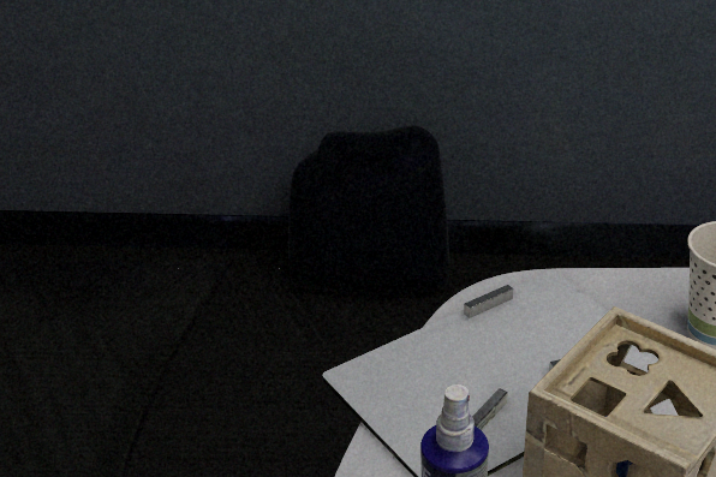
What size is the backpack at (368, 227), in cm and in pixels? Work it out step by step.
Actual size ~ 37.1 cm
Edge pixels: (368, 132), (368, 294)
Size in the image = 294 - 132 = 162 px
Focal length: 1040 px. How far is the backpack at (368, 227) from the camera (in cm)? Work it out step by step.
Depth = focal length * actual size / size in the image = 1040 * 37.1 / 162 = 238.2 cm
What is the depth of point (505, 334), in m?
1.09
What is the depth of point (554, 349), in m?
1.07
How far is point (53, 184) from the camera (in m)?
2.42
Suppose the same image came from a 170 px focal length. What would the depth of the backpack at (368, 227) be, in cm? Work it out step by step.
Depth = focal length * actual size / size in the image = 170 * 37.1 / 162 = 38.9 cm
